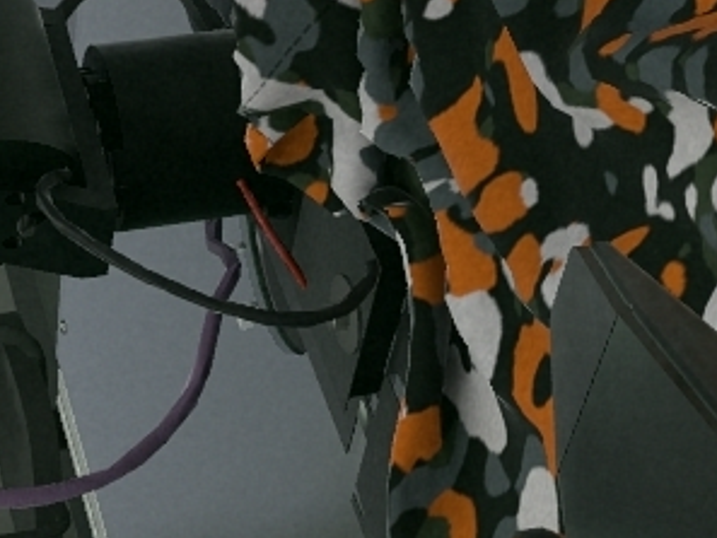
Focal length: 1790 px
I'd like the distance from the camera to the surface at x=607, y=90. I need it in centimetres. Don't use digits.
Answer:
thirty-eight centimetres
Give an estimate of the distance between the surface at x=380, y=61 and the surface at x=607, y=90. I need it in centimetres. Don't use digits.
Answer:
twelve centimetres
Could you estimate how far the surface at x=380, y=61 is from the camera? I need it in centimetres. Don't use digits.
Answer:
forty-eight centimetres
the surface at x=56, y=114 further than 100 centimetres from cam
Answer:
no
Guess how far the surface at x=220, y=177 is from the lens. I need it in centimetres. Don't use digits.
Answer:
fifty-eight centimetres
